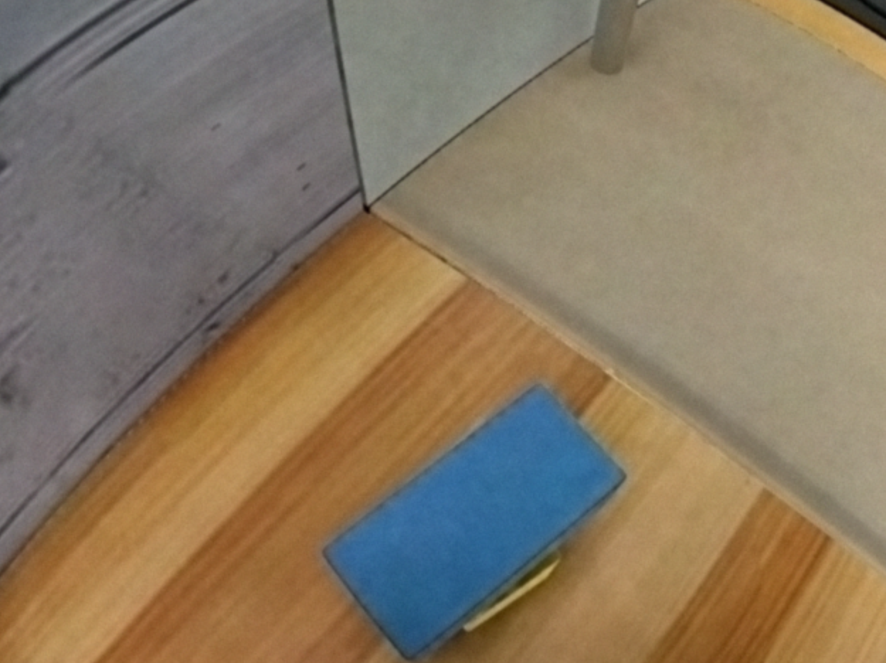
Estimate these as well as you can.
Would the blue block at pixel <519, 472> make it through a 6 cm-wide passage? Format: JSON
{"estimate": true}

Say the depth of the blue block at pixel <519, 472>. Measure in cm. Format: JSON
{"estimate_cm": 13.0}

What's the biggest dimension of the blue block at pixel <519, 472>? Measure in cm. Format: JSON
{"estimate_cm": 5.7}

